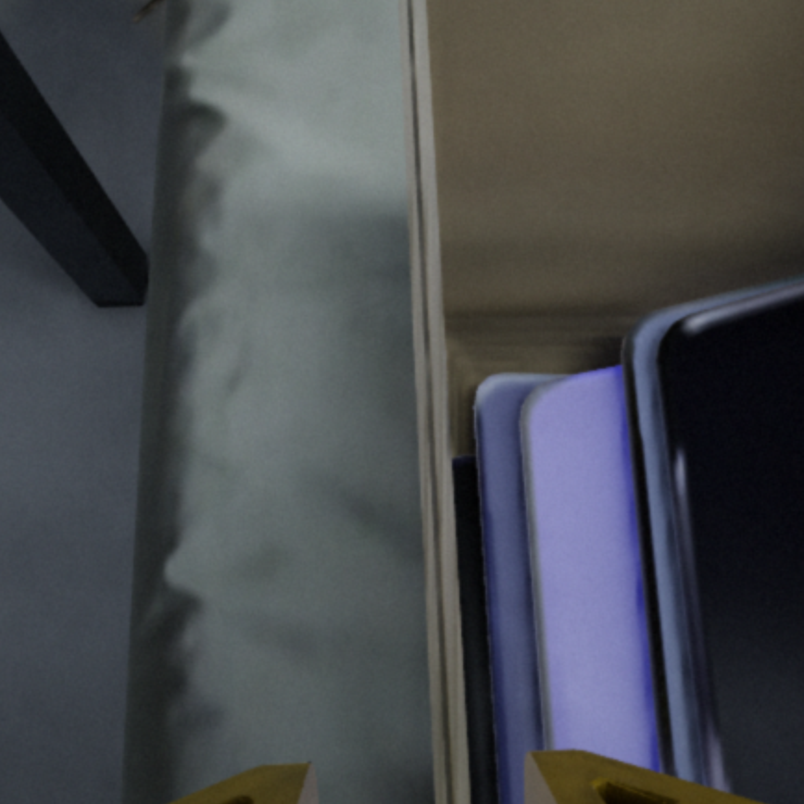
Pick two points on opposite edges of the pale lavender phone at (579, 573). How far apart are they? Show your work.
True size: about 2.8 cm
Endpoints: (531, 578), (640, 568)
Apparent size = sqrt((640 - 531)^2 + (578 - 568)^2) = 109 px
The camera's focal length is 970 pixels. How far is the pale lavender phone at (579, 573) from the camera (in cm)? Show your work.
Depth = focal length * true size / apparent size = 970 * 2.8 / 109 = 24.9 cm
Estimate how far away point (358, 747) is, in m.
0.27
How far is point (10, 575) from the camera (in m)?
0.75
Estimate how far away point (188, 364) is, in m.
0.31
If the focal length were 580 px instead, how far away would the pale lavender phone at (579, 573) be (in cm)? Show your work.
Depth = focal length * true size / apparent size = 580 * 2.8 / 109 = 14.9 cm
